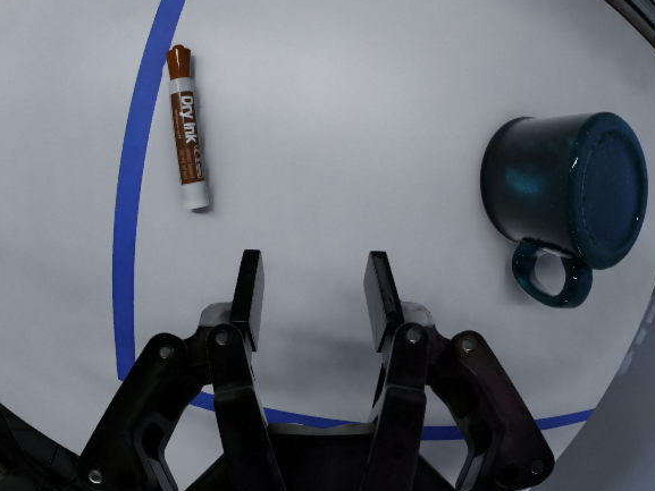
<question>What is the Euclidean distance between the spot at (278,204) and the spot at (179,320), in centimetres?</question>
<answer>approx. 12.9 centimetres</answer>
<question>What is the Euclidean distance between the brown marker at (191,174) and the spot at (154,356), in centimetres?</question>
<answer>approx. 13.8 centimetres</answer>
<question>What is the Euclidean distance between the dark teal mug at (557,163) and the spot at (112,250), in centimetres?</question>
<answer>approx. 31.7 centimetres</answer>
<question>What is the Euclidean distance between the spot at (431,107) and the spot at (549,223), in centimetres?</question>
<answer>approx. 11.4 centimetres</answer>
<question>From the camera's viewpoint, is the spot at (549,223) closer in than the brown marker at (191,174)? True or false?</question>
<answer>true</answer>
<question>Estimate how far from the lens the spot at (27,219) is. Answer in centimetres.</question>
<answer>approx. 20.3 centimetres</answer>
